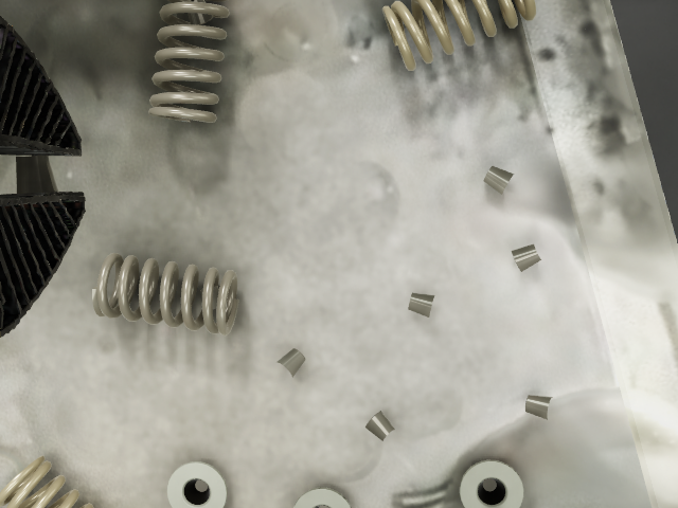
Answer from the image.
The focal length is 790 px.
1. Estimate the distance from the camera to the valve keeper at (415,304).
around 0.315m
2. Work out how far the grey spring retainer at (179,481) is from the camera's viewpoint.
around 0.323m
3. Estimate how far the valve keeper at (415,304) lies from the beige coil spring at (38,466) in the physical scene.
around 0.168m
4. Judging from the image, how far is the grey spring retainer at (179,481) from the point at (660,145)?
around 0.854m
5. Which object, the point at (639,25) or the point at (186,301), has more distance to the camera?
the point at (639,25)
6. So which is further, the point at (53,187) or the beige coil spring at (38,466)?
the beige coil spring at (38,466)
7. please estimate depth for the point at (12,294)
around 0.154m
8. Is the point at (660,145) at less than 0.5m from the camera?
no
